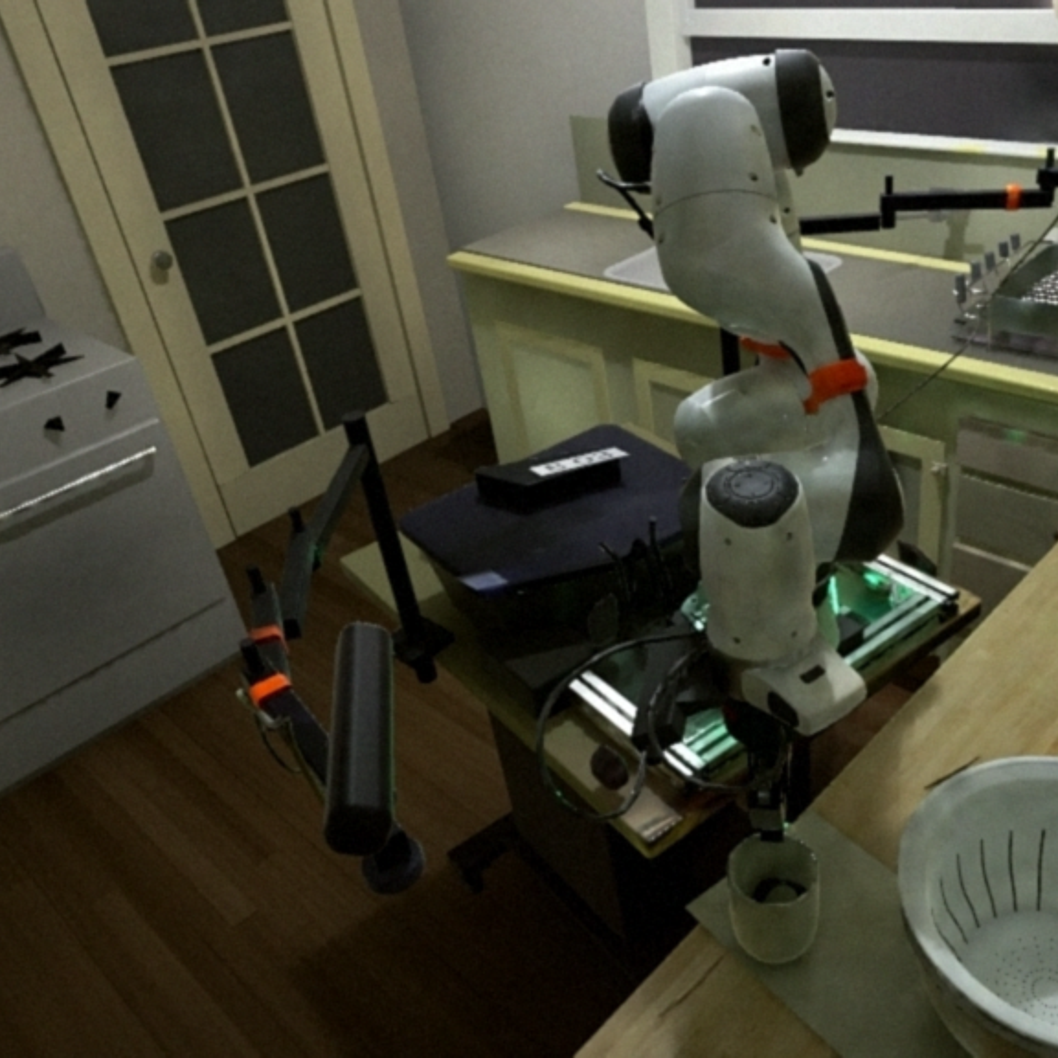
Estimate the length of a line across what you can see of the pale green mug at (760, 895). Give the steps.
Real size ≈ 7.9 cm
Edge pixels: (729, 898), (819, 890)
Apparent size = sqrt((819 - 729)^2 + (898 - 890)^2) = 90 px
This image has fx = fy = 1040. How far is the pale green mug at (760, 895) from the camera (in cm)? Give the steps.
Distance from the camera = focal length * real size / apparent size = 1040 * 7.9 / 90 = 91.3 cm
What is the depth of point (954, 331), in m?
2.128
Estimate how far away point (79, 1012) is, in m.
2.049
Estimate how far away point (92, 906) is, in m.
2.268
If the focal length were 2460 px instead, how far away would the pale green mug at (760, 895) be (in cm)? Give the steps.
Distance from the camera = focal length * real size / apparent size = 2460 * 7.9 / 90 = 215.9 cm
